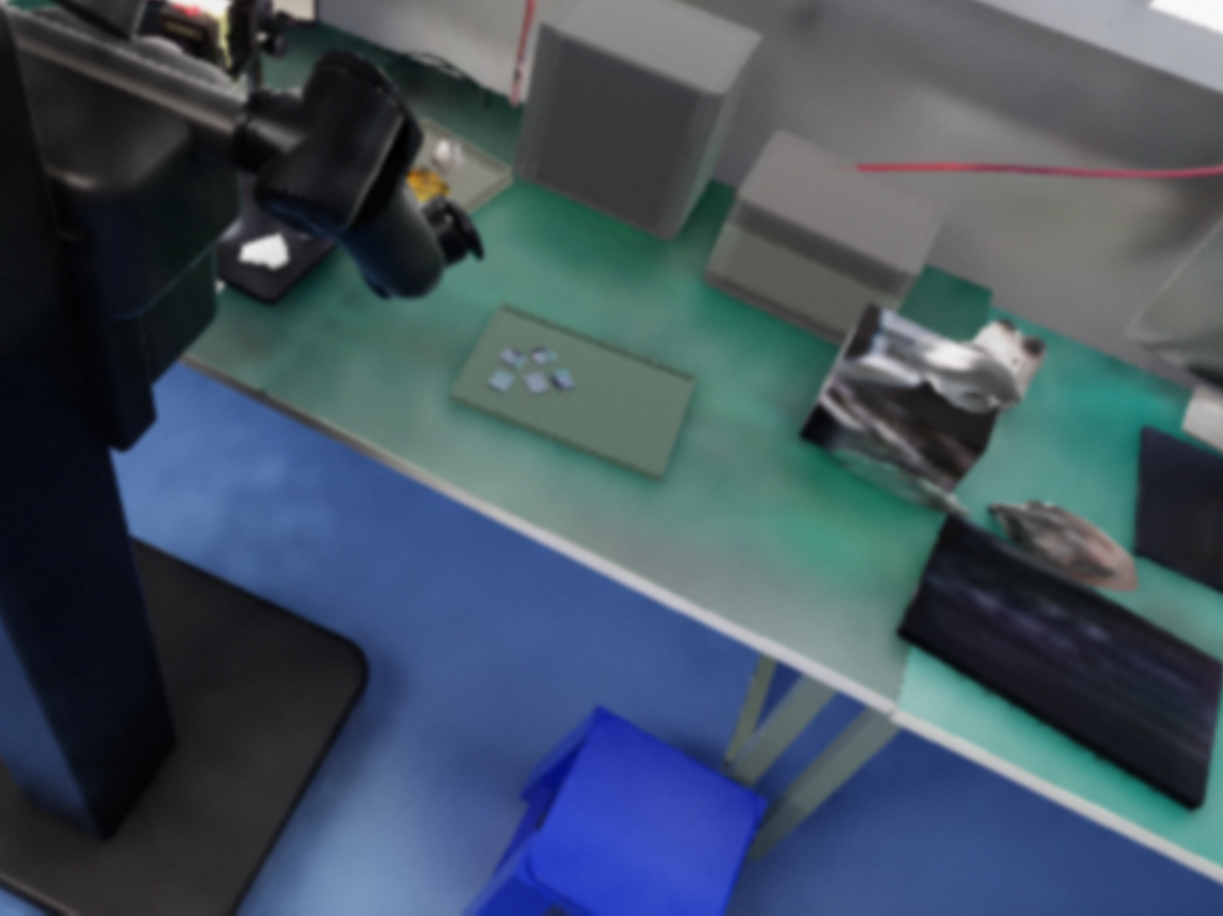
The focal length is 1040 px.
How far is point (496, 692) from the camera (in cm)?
202.1
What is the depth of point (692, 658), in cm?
214.1
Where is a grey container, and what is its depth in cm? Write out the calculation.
Location: (624, 52)
Edge pixels: (554, 6), (742, 81)
Size in the image = sqrt((742 - 554)^2 + (81 - 6)^2) = 202 px
Real size ≈ 31.1 cm
Depth = focal length * real size / size in the image = 1040 * 31.1 / 202 = 160.1 cm
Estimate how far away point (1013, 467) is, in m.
1.54
